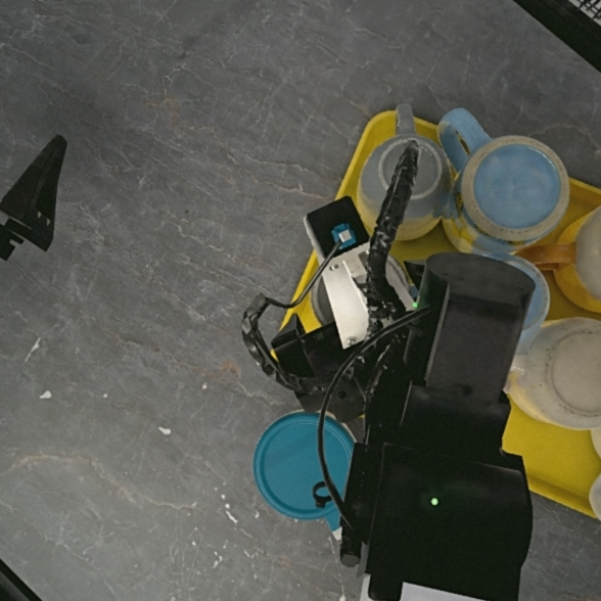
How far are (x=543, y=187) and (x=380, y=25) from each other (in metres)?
0.246

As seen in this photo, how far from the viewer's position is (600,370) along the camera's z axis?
0.566 metres

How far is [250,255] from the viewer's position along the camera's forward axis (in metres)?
0.689

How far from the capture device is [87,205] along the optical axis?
0.703 metres

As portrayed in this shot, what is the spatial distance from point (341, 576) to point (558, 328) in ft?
0.955

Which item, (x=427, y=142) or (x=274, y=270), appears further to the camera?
(x=274, y=270)

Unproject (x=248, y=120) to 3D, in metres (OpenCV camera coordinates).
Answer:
(-0.048, -0.169, 0.698)

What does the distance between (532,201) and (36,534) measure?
1.713ft

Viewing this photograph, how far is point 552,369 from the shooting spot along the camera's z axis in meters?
0.568

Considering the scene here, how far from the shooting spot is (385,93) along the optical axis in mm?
691

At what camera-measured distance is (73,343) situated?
0.693m

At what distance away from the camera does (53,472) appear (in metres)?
0.685

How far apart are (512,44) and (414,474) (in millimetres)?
491

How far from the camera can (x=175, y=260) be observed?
0.693m

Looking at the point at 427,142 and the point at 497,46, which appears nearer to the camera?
the point at 427,142

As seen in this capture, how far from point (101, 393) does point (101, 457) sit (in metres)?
0.059

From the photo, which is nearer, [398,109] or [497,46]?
[398,109]

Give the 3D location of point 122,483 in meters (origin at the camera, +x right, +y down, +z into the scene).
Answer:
(-0.164, 0.168, 0.681)

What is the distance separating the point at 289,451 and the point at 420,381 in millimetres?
249

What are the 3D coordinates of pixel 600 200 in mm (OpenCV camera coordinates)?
(267, -89, 658)

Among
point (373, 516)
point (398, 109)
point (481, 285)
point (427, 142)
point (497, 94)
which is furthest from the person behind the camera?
point (497, 94)

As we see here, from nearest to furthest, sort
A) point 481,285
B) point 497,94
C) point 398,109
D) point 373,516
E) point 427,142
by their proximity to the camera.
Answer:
point 373,516
point 481,285
point 427,142
point 398,109
point 497,94

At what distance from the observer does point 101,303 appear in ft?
2.279
